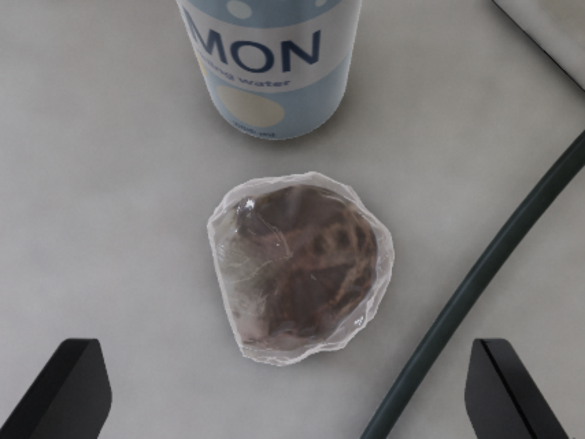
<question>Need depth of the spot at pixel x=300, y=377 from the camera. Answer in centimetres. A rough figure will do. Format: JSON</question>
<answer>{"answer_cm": 19}</answer>
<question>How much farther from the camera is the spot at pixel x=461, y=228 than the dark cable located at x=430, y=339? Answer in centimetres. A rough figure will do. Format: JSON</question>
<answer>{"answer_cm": 4}</answer>
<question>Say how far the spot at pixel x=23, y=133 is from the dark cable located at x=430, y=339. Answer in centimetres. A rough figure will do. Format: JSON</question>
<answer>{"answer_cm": 21}</answer>
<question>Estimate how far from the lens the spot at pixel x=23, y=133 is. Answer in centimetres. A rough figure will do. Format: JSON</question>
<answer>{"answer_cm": 22}</answer>
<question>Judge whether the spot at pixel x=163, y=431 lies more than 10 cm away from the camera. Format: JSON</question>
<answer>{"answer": true}</answer>
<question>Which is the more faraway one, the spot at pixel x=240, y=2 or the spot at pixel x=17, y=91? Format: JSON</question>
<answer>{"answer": "spot at pixel x=17, y=91"}</answer>
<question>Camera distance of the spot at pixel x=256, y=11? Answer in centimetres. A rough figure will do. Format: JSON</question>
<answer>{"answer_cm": 13}</answer>
